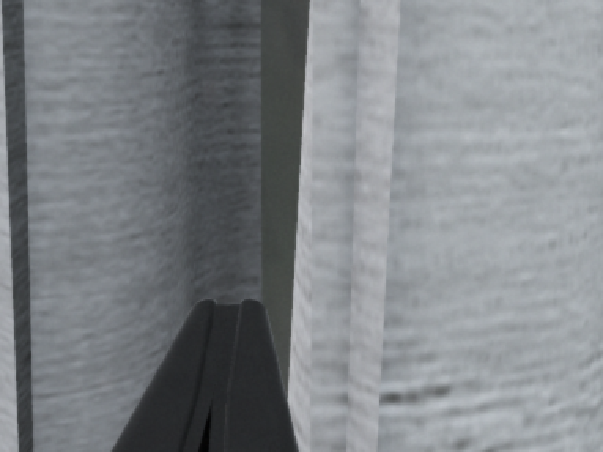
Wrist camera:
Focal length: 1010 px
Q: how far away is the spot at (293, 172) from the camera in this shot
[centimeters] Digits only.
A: 197.0
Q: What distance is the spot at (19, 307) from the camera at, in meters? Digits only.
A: 0.282
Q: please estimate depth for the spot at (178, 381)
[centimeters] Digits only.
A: 7.4
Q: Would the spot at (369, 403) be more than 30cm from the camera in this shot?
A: No.
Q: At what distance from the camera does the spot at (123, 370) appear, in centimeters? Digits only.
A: 23.1
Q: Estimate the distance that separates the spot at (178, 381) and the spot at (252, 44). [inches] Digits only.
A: 8.1
